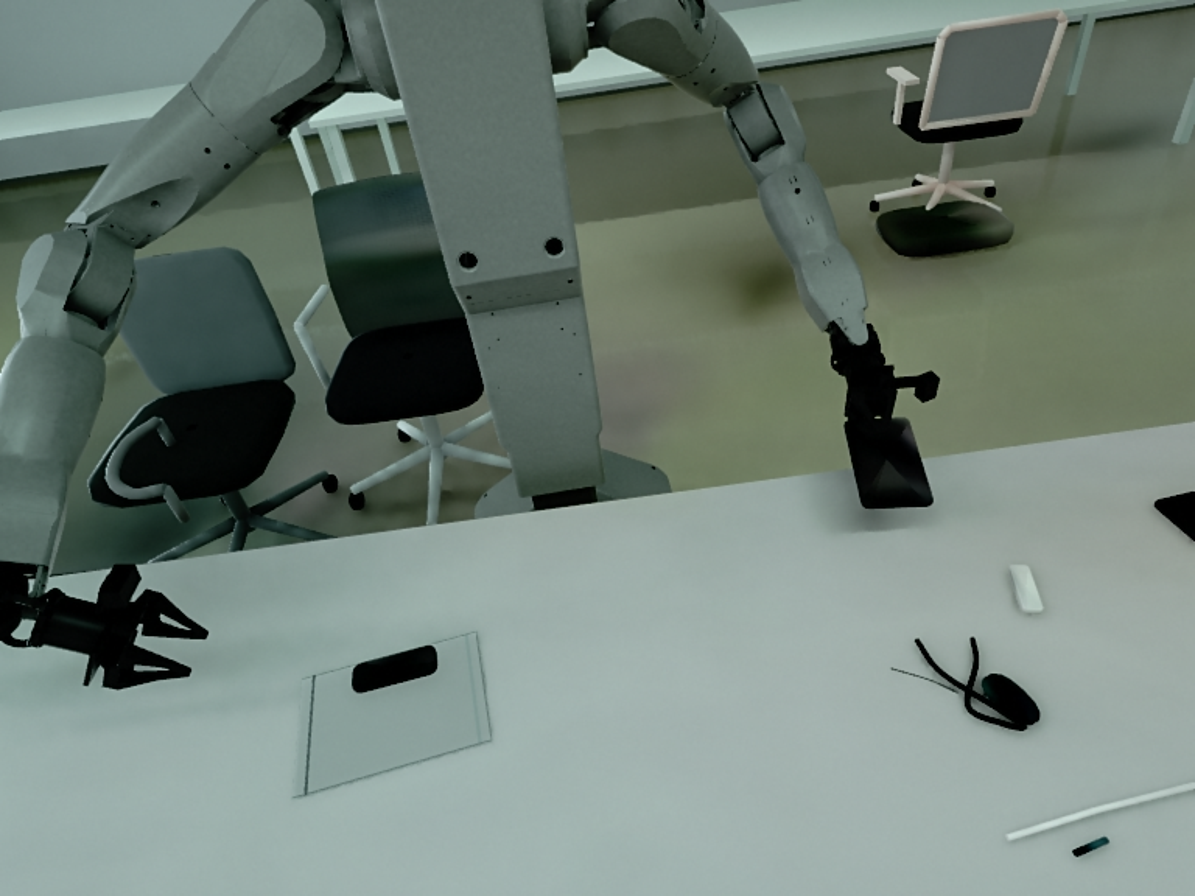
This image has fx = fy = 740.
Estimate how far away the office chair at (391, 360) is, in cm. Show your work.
Physical span ≈ 103.2 cm
Endpoints: (337, 185), (438, 509)
Apparent span = √((438 − 337)² + (509 − 185)²) = 339 px
Distance = focal length × physical span ÷ apparent span = 740 × 103.2 ÷ 339 = 225.3 cm
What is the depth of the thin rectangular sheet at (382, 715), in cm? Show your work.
Physical span ≈ 24.3 cm
Endpoints: (297, 739), (485, 687)
Apparent span = √((485 − 297)² + (739 − 687)²) = 195 px
Distance = focal length × physical span ÷ apparent span = 740 × 24.3 ÷ 195 = 92.2 cm
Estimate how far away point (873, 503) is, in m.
1.033
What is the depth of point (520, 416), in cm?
126.5
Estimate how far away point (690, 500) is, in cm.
119.8
